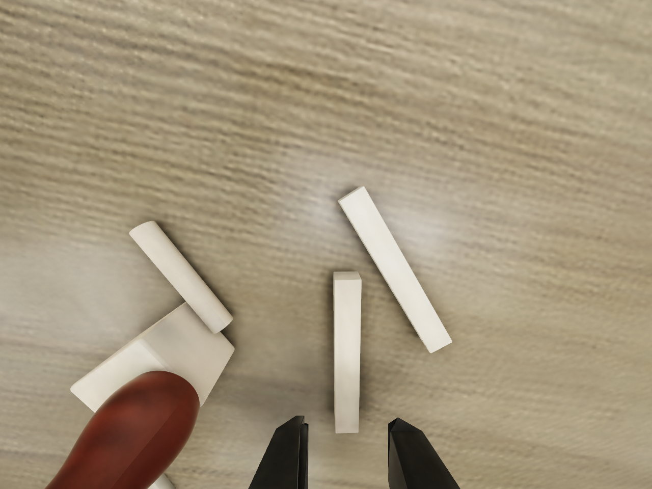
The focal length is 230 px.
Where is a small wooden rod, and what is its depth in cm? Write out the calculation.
Position in the image: (176, 270)
Endpoints: (139, 225), (225, 326)
Size in pixels = sqrt((225 - 139)^2 + (326 - 225)^2) = 133 px
Actual size: about 4.8 cm
Distance = focal length * actual size / size in pixels = 230 * 4.8 / 133 = 8.3 cm
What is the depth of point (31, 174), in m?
0.09
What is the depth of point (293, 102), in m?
0.08
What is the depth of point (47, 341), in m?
0.10
